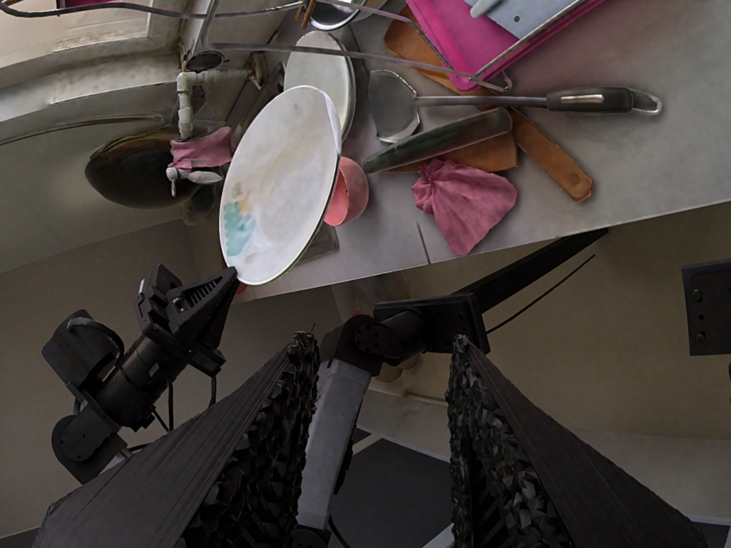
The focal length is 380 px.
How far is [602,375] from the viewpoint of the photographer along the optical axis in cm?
105.9

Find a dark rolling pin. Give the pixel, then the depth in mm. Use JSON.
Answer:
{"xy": [401, 151], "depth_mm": 431}

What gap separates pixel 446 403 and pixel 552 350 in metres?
0.72

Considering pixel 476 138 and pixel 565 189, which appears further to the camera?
pixel 476 138

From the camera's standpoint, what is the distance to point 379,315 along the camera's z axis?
0.60 metres

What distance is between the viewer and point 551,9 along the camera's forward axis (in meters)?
0.23

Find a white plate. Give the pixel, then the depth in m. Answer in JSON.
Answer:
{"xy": [289, 136], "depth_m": 0.371}

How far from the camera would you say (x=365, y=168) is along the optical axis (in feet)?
1.67

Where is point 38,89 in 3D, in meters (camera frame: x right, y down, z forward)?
(-0.679, -0.384, 0.515)

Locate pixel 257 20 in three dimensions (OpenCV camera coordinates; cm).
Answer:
(-20.3, -47.9, 58.7)

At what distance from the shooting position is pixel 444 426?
1.58 meters

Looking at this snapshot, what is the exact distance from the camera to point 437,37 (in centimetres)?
33.0

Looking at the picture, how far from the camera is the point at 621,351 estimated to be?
0.99 m

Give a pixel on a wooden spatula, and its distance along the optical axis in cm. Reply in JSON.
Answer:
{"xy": [567, 169], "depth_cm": 30.6}

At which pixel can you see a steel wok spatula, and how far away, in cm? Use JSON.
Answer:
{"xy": [388, 111], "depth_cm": 46.9}

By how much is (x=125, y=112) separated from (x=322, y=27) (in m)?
0.57

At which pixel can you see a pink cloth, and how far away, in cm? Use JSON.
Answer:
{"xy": [469, 207], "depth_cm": 40.9}

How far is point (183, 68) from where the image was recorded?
0.68 m

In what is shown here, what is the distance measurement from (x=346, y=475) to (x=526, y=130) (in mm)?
1486

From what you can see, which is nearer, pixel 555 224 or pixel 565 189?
pixel 565 189

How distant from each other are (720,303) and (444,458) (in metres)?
1.31

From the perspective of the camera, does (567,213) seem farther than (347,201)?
No
